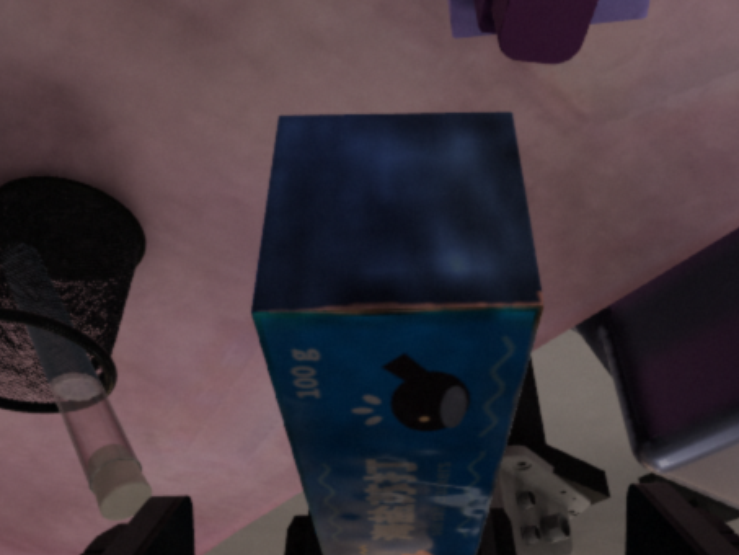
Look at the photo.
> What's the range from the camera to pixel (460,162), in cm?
approx. 14.1 centimeters
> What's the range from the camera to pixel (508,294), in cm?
approx. 11.9 centimeters
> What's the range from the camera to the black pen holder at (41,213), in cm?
approx. 37.4 centimeters
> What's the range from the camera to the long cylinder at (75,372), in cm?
approx. 33.0 centimeters
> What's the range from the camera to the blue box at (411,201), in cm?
approx. 13.4 centimeters
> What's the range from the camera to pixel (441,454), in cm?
approx. 16.1 centimeters
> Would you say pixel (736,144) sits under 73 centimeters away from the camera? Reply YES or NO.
YES
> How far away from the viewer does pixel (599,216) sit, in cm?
approx. 41.1 centimeters
